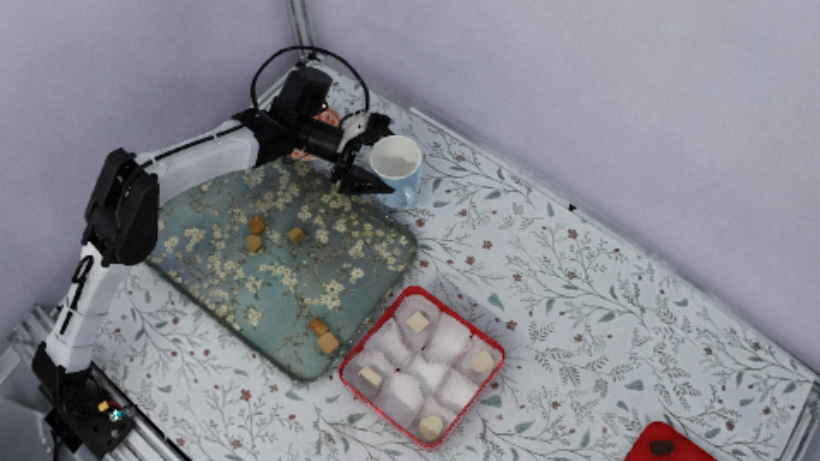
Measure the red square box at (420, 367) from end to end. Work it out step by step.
Physical size ≈ 19.5 cm
Edge pixels: (381, 418), (461, 316)
Apparent size = √((461 − 381)² + (418 − 316)²) = 130 px
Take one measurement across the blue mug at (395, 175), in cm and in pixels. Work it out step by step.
Physical size ≈ 11.7 cm
Edge pixels: (395, 135), (395, 206)
Apparent size = 206 − 135 = 71 px
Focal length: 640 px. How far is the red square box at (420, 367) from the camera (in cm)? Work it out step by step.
Depth = focal length × physical size ÷ apparent size = 640 × 19.5 ÷ 130 = 96.0 cm
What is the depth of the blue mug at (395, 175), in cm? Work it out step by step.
Depth = focal length × physical size ÷ apparent size = 640 × 11.7 ÷ 71 = 105.5 cm
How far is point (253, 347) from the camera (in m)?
0.959
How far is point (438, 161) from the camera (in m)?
1.104
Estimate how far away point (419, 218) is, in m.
1.060
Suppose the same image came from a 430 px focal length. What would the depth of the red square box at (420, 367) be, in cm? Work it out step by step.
Depth = focal length × physical size ÷ apparent size = 430 × 19.5 ÷ 130 = 64.5 cm
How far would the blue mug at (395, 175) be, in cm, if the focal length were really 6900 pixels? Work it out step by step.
Depth = focal length × physical size ÷ apparent size = 6900 × 11.7 ÷ 71 = 1137.0 cm
